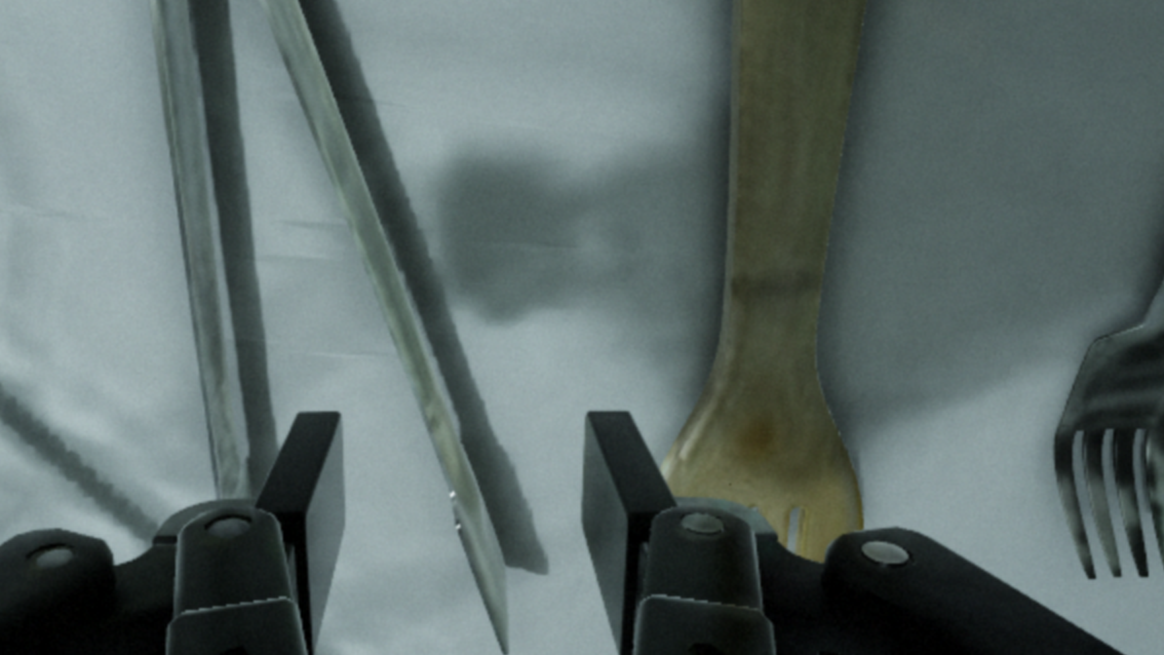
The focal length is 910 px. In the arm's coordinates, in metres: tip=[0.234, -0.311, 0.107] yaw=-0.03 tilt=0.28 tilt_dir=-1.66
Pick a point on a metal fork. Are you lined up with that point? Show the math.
Metal fork: at (1145, 396)
Where the gripper would land: (465, 255)
Offset right in the image ≈ 0.172 m
Offset up in the image ≈ -0.037 m
Image right, in the arm's axes = (cos(yaw), sin(yaw)) = (cos(-0.03), sin(-0.03)) = (1.000, -0.030)
Image up, in the arm's axes = (-sin(yaw), cos(yaw)) = (0.030, 1.000)
Move = offset right · image right + offset up · image up = 0.172 · (1.000, -0.030) + (-0.037) · (0.030, 1.000) = (0.171, -0.042) m
Goal = tip + move = (0.234, -0.311) + (0.171, -0.042) = (0.405, -0.353) m
Distance to move = √(0.171² + (-0.042)²) = 0.176 m
Lined up (within 0.02 m)? 0.176 ≥ 0.02, so no
